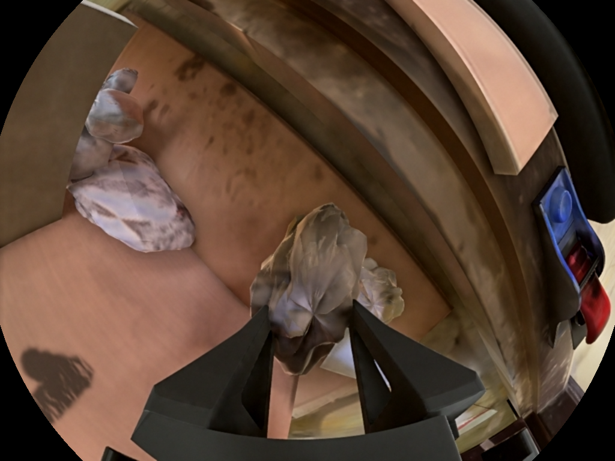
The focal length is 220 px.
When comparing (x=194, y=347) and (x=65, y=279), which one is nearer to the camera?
(x=65, y=279)

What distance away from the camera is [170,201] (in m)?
0.16

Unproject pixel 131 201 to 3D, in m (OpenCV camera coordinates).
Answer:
(-0.121, -0.020, 0.118)

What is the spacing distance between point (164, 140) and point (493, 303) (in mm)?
298

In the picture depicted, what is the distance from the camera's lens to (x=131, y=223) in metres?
0.11

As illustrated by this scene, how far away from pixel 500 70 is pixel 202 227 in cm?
22.6

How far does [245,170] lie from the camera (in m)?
0.16

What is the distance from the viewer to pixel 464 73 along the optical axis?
0.06 metres

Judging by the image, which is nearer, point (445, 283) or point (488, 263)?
point (488, 263)

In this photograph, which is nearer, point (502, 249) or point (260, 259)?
point (502, 249)

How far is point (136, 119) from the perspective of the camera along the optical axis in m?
0.10

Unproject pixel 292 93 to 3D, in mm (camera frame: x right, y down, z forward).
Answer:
(-13, -112, 158)

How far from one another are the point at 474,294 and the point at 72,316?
9.54 inches

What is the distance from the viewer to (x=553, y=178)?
0.237 feet

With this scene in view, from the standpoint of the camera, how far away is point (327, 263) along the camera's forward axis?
8.8 centimetres

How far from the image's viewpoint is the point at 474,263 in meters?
0.11

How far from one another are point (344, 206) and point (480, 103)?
0.11 meters
